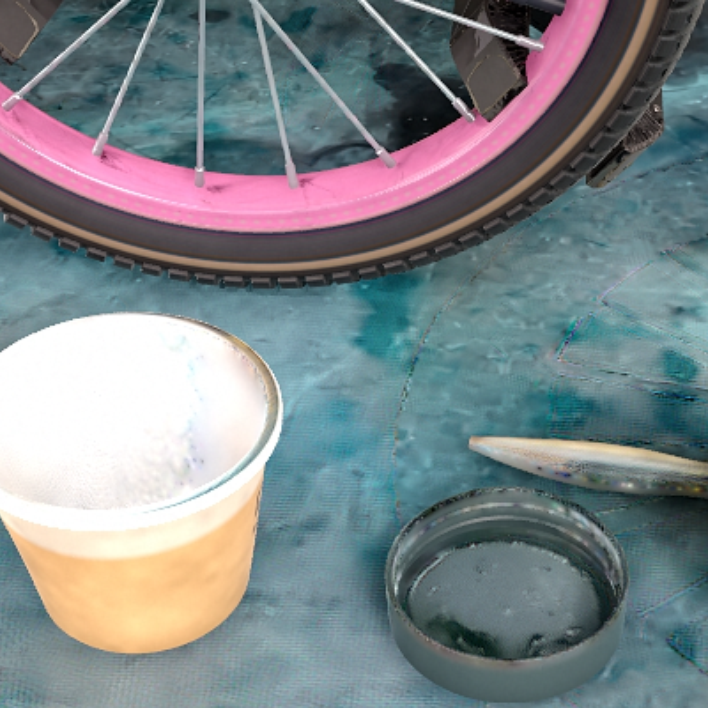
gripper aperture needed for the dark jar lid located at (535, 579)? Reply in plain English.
About 8.8 cm.
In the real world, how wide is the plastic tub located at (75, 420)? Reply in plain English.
Just about 10.9 cm.
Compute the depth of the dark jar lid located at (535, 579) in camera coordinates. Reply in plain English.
65.0 cm or so.
